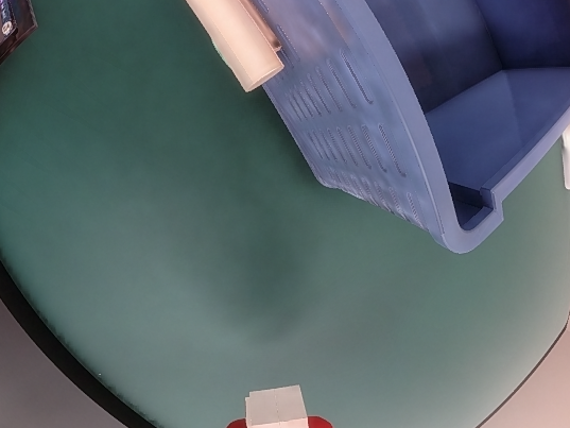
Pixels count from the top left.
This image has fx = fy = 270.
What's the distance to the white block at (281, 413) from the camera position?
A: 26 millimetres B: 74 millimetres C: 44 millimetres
B
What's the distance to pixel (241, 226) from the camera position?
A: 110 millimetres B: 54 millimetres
A
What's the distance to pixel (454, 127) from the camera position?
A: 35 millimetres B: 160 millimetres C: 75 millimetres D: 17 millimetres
C
